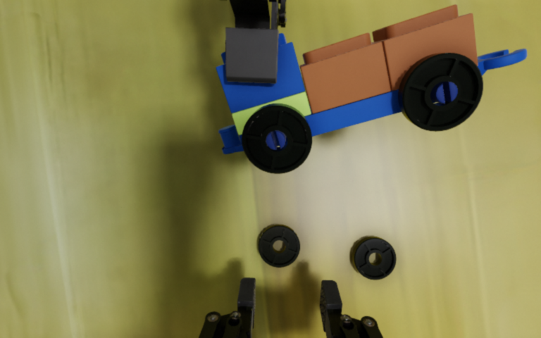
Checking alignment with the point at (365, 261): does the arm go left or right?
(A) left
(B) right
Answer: (B) right
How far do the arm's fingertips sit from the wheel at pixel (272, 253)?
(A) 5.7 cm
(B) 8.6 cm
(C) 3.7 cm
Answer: (C) 3.7 cm
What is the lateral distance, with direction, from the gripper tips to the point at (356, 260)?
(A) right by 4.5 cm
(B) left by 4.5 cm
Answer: (A) right by 4.5 cm
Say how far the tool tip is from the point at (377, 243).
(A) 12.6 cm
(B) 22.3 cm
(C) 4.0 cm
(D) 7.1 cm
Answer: (D) 7.1 cm
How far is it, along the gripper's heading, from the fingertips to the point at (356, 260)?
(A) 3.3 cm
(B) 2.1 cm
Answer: (A) 3.3 cm
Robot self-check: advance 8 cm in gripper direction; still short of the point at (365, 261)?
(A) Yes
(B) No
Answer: (B) No
